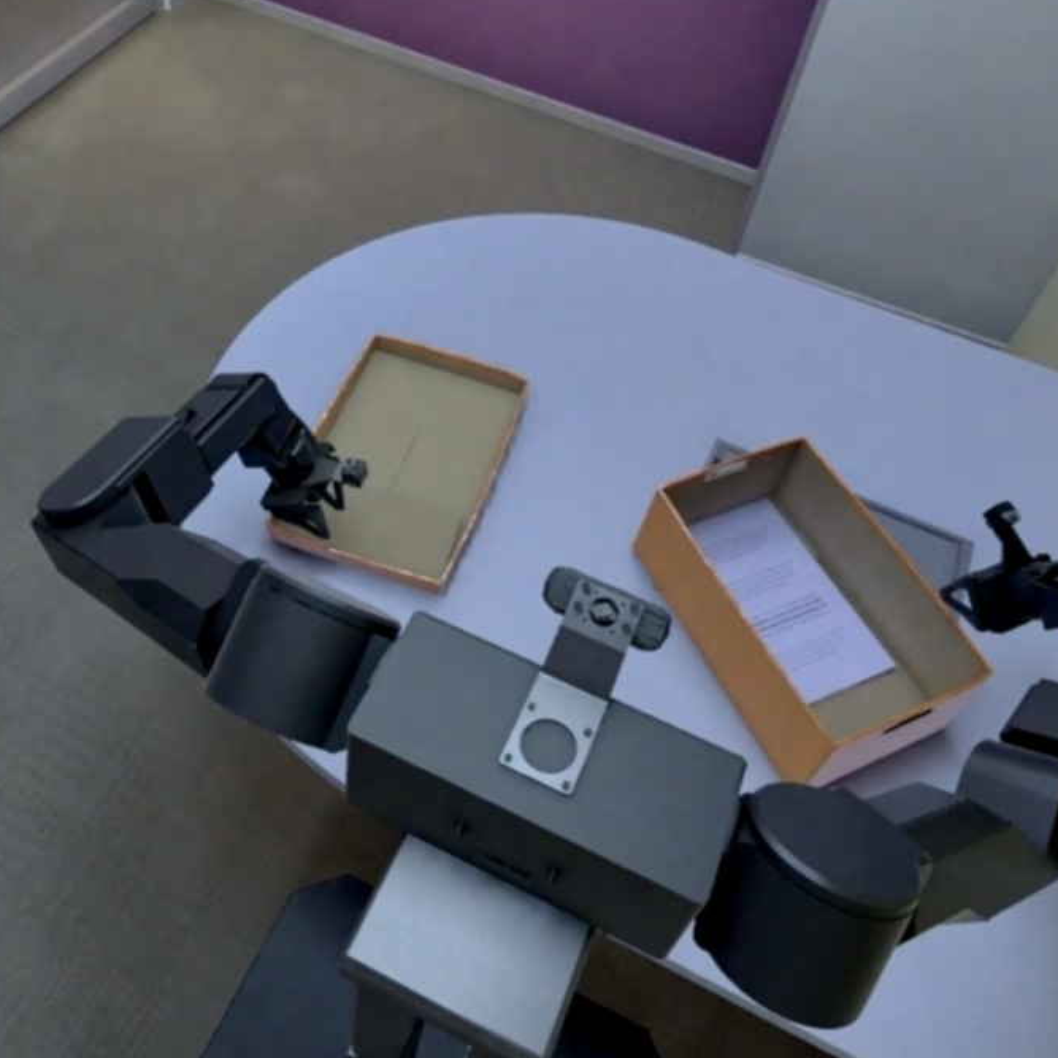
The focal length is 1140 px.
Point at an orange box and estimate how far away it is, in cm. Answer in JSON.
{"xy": [908, 689], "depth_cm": 148.0}
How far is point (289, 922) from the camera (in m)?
1.666
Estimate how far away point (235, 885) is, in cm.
194.0
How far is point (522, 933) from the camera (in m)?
0.810
